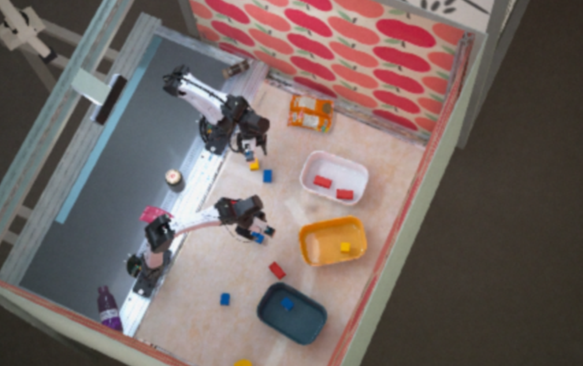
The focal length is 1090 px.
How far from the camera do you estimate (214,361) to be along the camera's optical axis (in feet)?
13.03

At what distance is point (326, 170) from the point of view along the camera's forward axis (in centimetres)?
416.2

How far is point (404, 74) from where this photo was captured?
376.8cm

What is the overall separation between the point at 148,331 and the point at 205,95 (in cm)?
89.8

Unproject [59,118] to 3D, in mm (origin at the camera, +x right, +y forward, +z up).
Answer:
(-695, 3269, 193)

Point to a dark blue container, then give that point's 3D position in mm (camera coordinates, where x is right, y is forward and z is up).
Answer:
[304, 328], at (48, 3986, -532)

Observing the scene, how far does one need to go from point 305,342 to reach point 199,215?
653 mm

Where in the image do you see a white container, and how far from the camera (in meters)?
(320,165), 4.170 meters

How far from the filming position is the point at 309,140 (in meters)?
4.21

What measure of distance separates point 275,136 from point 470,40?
1.12m

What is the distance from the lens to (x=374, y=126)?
4238 millimetres

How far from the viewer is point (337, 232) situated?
13.410ft

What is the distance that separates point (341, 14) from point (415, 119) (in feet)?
2.47

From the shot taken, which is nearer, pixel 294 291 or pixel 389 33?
pixel 389 33

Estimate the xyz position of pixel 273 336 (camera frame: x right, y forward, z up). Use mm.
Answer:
(-68, 3986, -561)

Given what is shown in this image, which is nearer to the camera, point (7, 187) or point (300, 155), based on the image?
point (7, 187)

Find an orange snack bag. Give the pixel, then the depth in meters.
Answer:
[300, 117], 4.205 meters

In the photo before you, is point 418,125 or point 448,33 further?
point 418,125

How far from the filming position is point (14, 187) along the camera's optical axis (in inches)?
124.34

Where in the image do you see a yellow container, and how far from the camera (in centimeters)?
(326,241), 407.8 centimeters

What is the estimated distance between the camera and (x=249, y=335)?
3.99 m
